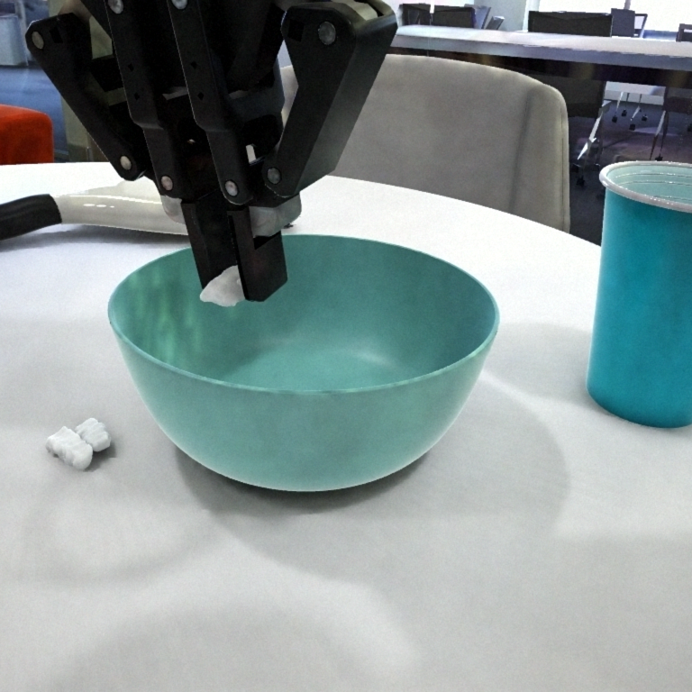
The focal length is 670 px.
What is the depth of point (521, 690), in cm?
20.8
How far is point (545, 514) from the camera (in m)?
0.281
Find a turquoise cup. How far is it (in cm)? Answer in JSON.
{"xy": [675, 326], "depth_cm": 31.2}
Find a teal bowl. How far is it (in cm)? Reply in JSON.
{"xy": [321, 379], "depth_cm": 36.2}
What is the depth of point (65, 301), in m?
0.444
